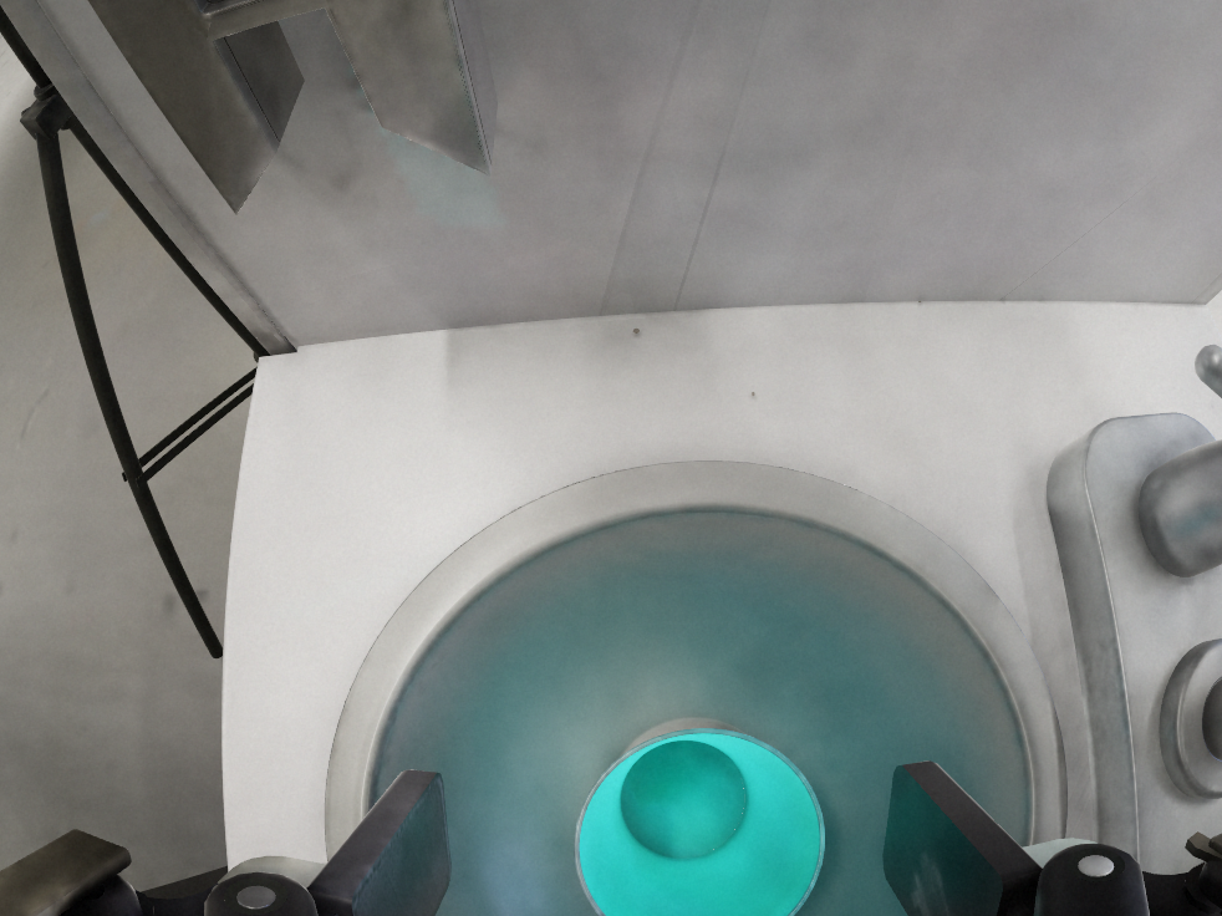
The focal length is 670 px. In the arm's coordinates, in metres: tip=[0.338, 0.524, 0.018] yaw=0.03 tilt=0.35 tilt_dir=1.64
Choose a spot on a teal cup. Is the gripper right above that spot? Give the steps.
Teal cup: at (652, 833)
Where the gripper would land: (662, 766)
Gap right in the picture ≈ -0.003 m
Gap up in the picture ≈ -0.020 m
Picture right, in the arm's axes = (cos(yaw), sin(yaw)) = (cos(0.03), sin(0.03)) = (1.000, 0.030)
Picture up, in the arm's axes = (-sin(yaw), cos(yaw)) = (-0.030, 1.000)
Move = gap right × picture right + gap up × picture up = -0.003 × (1.000, 0.030) + (-0.020) × (-0.030, 1.000) = (-0.002, -0.020) m
Target = tip + move = (0.338, 0.524) + (-0.002, -0.020) = (0.336, 0.504) m
Distance to move = √((-0.002)² + (-0.020)²) = 0.02010 m
Lined up (within 0.02 m)? 0.02010 ≥ 0.02, so no
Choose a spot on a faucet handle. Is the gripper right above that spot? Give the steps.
Faucet handle: at (1179, 520)
Where the gripper would land: (662, 766)
Gap right in the picture ≈ 0.111 m
Gap up in the picture ≈ 0.045 m
Picture right, in the arm's axes = (cos(yaw), sin(yaw)) = (cos(0.03), sin(0.03)) = (1.000, 0.030)
Picture up, in the arm's axes = (-sin(yaw), cos(yaw)) = (-0.030, 1.000)
Move = gap right × picture right + gap up × picture up = 0.111 × (1.000, 0.030) + 0.045 × (-0.030, 1.000) = (0.110, 0.048) m
Target = tip + move = (0.338, 0.524) + (0.110, 0.048) = (0.448, 0.572) m
Distance to move = √(0.110² + 0.048²) = 0.120 m
Lined up (within 0.02 m)? 0.120 ≥ 0.02, so no
